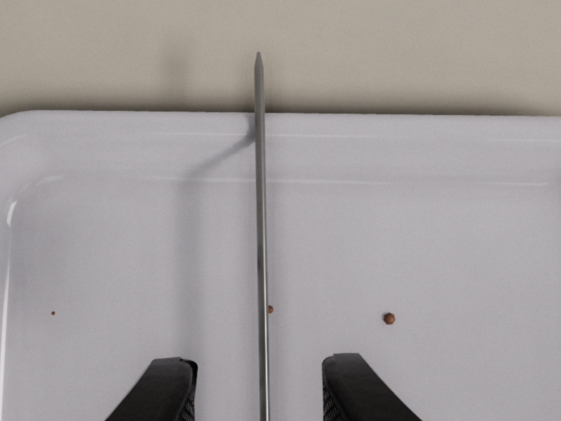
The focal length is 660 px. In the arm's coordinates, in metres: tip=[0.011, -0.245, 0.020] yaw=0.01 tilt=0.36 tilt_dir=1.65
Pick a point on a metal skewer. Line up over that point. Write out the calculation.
Metal skewer: pixel (261, 278)
Spot straight below the gripper: (261, 360)
Gap right in the image: about 0.000 m
Gap up in the image: about 0.020 m
Image right, in the arm's axes = (cos(yaw), sin(yaw)) = (cos(0.01), sin(0.01)) = (1.000, 0.010)
Image up, in the arm's axes = (-sin(yaw), cos(yaw)) = (-0.010, 1.000)
Move = gap right * image right + gap up * image up = 0.000 * (1.000, 0.010) + 0.020 * (-0.010, 1.000) = (0.000, 0.020) m
Target = tip + move = (0.011, -0.245) + (0.000, 0.020) = (0.011, -0.225) m
Length of the move = sqrt(0.000^2 + 0.020^2) = 0.02000 m
Lined up before the move (within 0.02 m)? 0.02000 >= 0.02, so no
